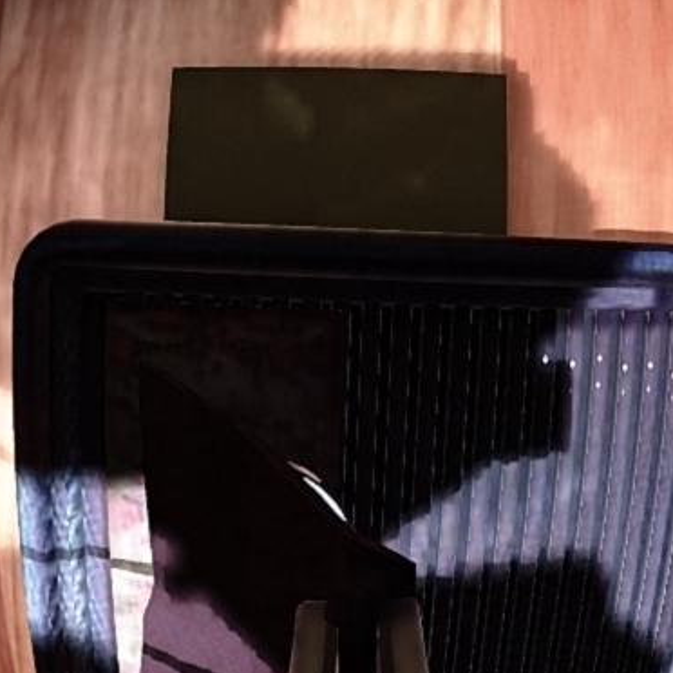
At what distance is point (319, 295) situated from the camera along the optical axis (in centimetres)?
21.0

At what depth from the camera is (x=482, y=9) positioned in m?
0.247

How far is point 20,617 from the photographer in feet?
0.899

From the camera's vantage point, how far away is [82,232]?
7.93 inches

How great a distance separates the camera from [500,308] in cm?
21.3

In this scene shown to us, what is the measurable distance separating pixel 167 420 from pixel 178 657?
0.217ft

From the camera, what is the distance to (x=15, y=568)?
27.2cm

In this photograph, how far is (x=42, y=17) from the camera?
0.249 meters

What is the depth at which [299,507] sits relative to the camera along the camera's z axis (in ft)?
0.418

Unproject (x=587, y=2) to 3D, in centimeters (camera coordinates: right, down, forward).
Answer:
(10.4, -13.5, 24.6)

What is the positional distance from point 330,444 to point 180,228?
0.266 feet

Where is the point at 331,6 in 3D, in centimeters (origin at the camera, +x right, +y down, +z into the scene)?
(-0.2, -12.9, 24.8)

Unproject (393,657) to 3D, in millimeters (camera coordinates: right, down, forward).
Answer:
(8, 46, 92)

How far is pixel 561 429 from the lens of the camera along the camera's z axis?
8.52 inches

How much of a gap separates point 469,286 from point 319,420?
62mm

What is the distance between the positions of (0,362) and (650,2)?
312mm
